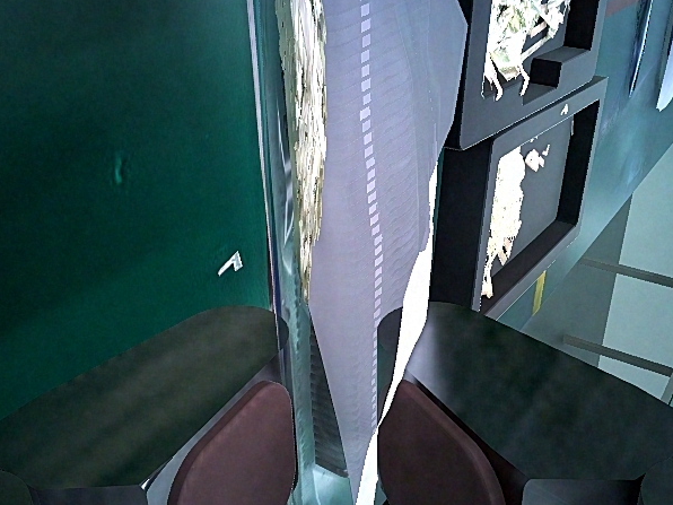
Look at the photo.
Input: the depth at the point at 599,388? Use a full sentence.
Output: In this image, the depth of the point at 599,388 is roughly 113 mm.
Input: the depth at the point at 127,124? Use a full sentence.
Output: In this image, the depth of the point at 127,124 is roughly 203 mm.
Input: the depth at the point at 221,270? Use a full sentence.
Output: In this image, the depth of the point at 221,270 is roughly 251 mm.
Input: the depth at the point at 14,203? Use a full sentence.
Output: In this image, the depth of the point at 14,203 is roughly 179 mm.
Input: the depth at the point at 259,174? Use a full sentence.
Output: In this image, the depth of the point at 259,174 is roughly 258 mm.
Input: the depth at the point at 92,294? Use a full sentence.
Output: In this image, the depth of the point at 92,294 is roughly 208 mm.
